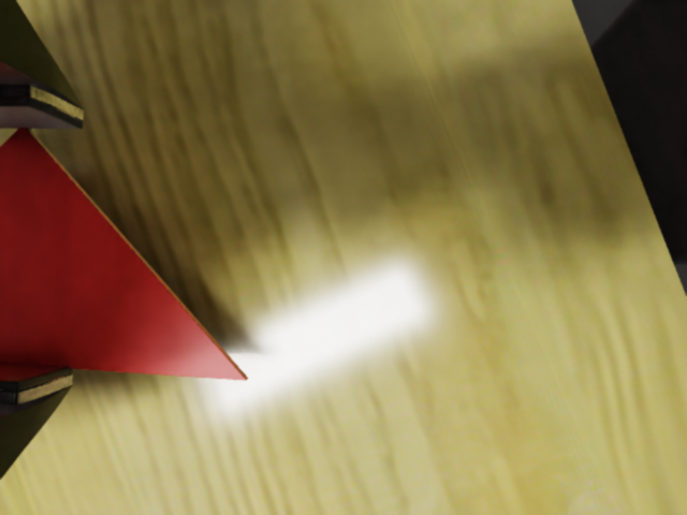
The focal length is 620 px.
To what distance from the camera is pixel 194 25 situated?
17.6cm

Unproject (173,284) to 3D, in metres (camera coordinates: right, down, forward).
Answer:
(-0.048, 0.008, 0.175)

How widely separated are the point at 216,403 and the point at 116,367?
3.2 cm

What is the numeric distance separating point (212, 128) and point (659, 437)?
0.483 feet

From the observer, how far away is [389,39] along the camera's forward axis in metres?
0.171

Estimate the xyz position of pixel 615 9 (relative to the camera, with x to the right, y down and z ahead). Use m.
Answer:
(0.276, -0.252, 0.630)

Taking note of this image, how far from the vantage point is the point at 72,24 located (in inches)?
7.03

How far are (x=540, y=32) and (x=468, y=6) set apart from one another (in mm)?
21

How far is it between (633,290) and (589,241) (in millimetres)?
17

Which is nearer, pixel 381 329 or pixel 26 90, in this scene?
pixel 26 90

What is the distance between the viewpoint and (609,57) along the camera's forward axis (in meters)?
0.372

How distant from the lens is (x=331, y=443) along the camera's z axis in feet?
0.561

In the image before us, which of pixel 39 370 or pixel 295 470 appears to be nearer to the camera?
pixel 39 370

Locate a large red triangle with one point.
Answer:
[110,302]

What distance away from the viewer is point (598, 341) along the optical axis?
0.165 meters

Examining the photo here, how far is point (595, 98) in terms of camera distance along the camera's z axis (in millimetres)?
166

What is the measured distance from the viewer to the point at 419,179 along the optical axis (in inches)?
6.68

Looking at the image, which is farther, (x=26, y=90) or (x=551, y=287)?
(x=551, y=287)
